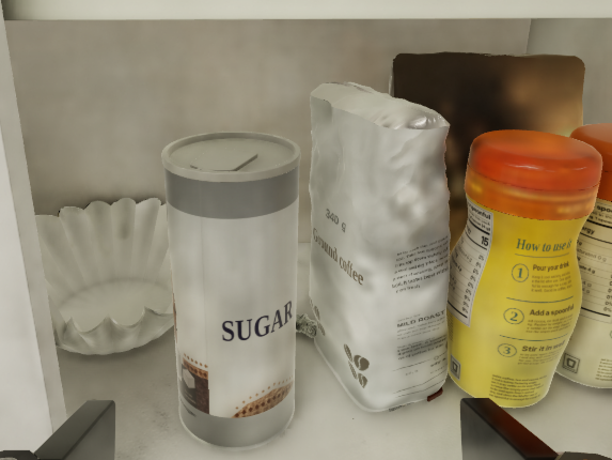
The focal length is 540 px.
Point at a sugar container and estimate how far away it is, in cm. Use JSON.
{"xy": [247, 227], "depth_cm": 27.7}
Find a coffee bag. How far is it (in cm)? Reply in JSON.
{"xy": [396, 358], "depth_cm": 34.7}
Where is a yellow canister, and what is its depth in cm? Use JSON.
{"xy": [504, 294], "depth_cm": 32.4}
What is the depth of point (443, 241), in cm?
33.1
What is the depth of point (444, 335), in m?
0.355
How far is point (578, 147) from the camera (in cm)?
32.1
